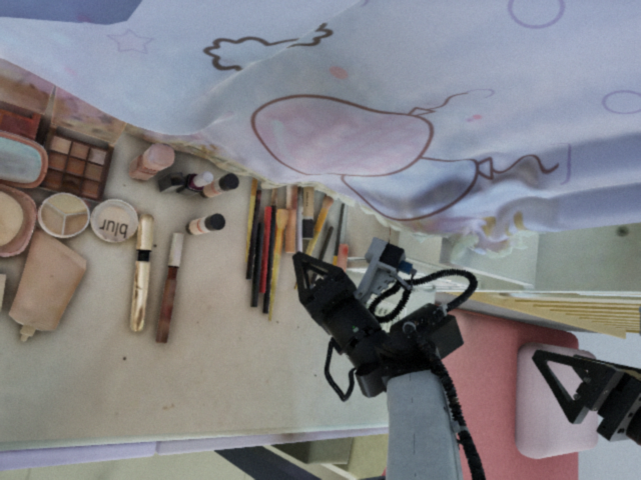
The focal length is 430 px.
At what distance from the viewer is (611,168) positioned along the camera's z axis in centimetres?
39.1

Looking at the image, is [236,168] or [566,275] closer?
[236,168]

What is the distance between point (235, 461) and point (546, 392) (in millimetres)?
1165

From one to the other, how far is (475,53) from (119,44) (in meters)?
0.229

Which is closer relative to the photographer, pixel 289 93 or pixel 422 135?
pixel 289 93

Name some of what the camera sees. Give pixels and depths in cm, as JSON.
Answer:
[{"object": "pink foundation tube", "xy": [39, 284], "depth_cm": 44.1}, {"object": "thin yellow handled brush", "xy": [254, 186], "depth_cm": 62.0}, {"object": "pink cosmetic bottle", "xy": [136, 172], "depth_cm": 49.9}]

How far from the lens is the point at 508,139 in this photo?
0.414m

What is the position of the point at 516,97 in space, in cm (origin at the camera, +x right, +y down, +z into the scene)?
(16.1, -11.7, 35.6)

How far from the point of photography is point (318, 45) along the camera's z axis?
1.051ft

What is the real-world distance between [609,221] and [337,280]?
0.295m

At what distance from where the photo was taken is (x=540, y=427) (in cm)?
150.2

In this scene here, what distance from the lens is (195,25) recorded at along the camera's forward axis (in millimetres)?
246

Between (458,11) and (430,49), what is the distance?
3.8cm

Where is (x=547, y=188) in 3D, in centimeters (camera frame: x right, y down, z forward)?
(23.2, -5.3, 44.4)

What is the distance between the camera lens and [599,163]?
1.313 feet

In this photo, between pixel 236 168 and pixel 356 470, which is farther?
pixel 356 470

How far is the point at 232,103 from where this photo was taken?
401 millimetres

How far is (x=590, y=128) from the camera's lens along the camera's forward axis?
1.213ft
